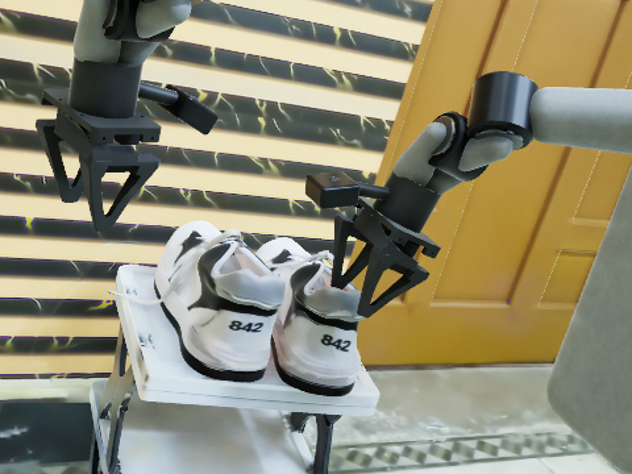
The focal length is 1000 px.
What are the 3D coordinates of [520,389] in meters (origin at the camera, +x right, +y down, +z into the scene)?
(0.419, 0.311, 2.033)

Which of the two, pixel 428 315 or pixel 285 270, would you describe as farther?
pixel 428 315

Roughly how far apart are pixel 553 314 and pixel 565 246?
0.532 ft

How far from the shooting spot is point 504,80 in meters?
0.932

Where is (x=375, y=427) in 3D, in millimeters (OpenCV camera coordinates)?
(104, 329, 1725)

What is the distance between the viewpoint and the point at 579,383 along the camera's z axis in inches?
23.03

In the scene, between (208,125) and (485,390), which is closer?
(208,125)

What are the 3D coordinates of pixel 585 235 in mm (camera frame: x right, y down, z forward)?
(551, -4, 2029)

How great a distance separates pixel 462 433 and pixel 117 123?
1135mm

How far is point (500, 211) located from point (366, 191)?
95.6 centimetres

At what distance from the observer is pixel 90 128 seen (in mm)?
816

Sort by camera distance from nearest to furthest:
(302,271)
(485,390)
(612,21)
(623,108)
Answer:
1. (623,108)
2. (302,271)
3. (612,21)
4. (485,390)

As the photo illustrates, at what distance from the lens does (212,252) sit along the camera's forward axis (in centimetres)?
109.0

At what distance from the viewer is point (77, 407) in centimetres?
137.1

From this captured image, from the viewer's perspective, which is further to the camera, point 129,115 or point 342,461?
point 342,461

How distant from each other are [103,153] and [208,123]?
126 mm

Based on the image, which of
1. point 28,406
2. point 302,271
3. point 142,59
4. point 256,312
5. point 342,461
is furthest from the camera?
point 342,461

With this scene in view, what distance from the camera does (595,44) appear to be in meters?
1.825

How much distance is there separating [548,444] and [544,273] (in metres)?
0.363

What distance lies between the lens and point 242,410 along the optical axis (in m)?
1.331

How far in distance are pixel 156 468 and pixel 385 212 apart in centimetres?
41.6

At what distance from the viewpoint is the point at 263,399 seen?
107.2 centimetres

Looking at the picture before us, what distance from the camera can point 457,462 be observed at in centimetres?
168.6
